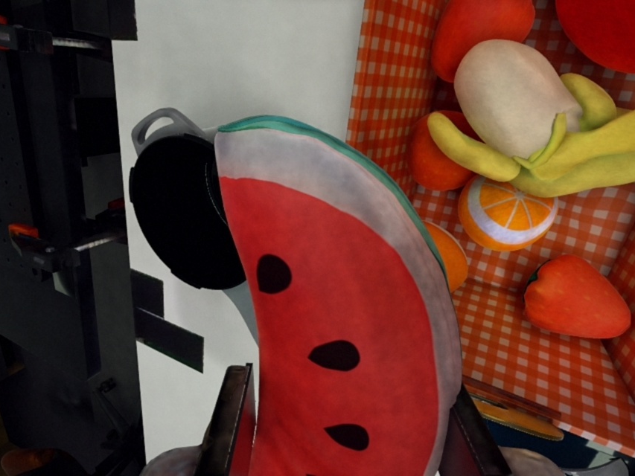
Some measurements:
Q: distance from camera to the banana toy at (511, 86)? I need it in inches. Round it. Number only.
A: 7
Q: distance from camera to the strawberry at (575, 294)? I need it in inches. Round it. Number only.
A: 9
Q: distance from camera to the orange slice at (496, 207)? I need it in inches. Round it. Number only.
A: 9
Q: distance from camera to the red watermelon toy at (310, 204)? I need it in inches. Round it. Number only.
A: 3
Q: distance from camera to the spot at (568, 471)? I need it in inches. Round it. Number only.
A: 10
